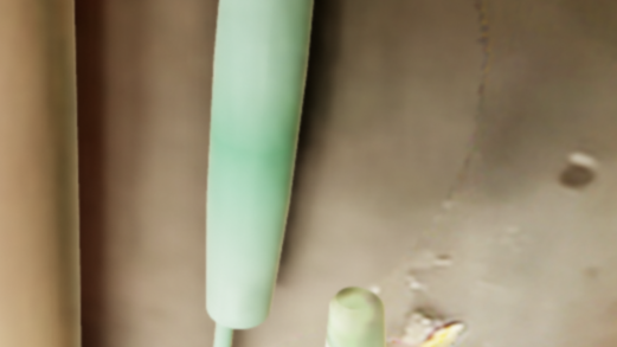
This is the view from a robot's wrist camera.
- Say the depth of the green screwdriver @ [246, 50]. I need it in cm.
- The depth is 12.2 cm.
- Find the depth of the surface at [4, 57]. I need it in cm.
- 11.2 cm from the camera.
- So how far away from us is the surface at [32, 12] in this picture? I need it in cm.
- Roughly 11.2 cm from the viewpoint.
- Can you tell how far the surface at [31, 284] is from the camera? I need it in cm.
- About 14.1 cm from the camera.
- What's the depth of the surface at [354, 321] in this frame? I need it in cm.
- Close to 9.1 cm.
